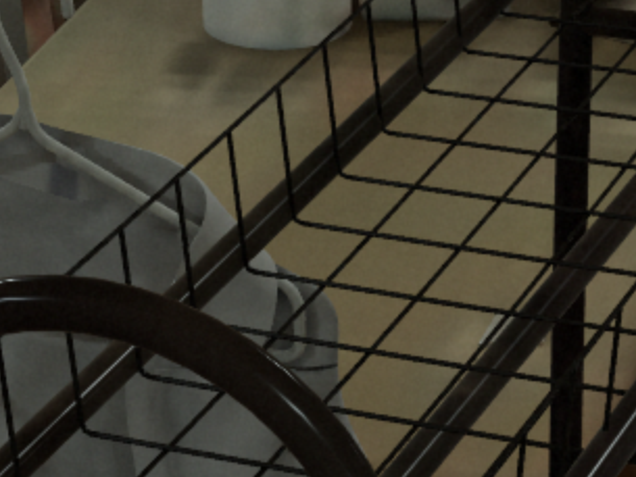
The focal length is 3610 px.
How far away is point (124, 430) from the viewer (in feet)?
7.39

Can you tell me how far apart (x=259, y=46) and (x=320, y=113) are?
191 millimetres

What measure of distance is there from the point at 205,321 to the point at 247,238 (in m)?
0.41

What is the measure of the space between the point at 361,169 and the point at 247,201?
13.4 centimetres

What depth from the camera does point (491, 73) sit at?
3.76m

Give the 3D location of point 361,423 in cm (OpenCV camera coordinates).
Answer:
(3.7, 15.5, 302.8)

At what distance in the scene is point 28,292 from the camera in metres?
1.20

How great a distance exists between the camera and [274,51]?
3.82 metres

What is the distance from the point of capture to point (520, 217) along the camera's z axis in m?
3.42

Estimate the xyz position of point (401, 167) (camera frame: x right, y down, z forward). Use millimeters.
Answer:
(82, -69, 3531)

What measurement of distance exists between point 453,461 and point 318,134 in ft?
2.35

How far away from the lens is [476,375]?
1.59m

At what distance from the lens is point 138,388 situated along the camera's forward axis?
216.9 cm

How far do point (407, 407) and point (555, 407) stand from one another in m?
0.94

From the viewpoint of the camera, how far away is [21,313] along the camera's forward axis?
1.20 metres

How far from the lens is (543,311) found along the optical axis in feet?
5.43

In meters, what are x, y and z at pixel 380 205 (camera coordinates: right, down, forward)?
(0.060, -0.032, 3.447)

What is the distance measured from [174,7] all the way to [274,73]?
0.23 m
